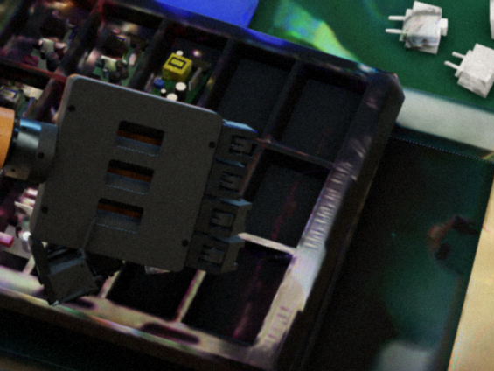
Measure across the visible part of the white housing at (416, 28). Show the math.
Physical span ≈ 5.0 cm
Opposite edges: (412, 48), (422, 2)
Apparent span = √((422 − 412)² + (48 − 2)²) = 47 px
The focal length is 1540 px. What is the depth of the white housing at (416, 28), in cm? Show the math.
Distance = focal length × physical span / apparent span = 1540 × 5.0 / 47 = 163.8 cm
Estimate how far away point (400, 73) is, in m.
1.583
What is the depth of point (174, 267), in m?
1.175
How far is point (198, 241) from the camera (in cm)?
117.5
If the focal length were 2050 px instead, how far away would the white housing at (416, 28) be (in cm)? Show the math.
Distance = focal length × physical span / apparent span = 2050 × 5.0 / 47 = 218.1 cm
